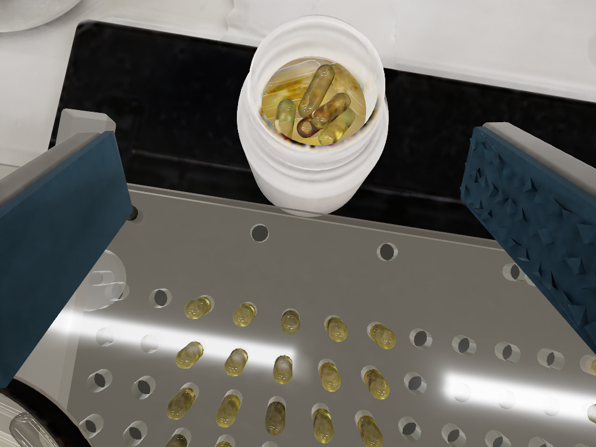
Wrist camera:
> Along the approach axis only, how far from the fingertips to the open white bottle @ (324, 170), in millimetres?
approx. 25 millimetres
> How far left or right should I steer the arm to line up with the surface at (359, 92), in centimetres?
right: 2 centimetres
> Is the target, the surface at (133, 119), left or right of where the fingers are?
left
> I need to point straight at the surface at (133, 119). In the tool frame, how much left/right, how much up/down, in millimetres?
left: 71 millimetres; down: 13 millimetres
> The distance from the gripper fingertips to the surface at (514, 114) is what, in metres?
approx. 0.14 metres
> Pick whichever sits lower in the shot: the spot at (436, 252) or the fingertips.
the spot at (436, 252)
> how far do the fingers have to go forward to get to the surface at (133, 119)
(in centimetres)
approx. 10 centimetres
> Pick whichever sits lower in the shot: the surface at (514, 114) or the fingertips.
the fingertips
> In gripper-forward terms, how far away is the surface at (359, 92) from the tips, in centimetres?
approx. 5 centimetres
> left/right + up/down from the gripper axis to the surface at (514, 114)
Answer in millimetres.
right: 103 millimetres; down: 12 millimetres
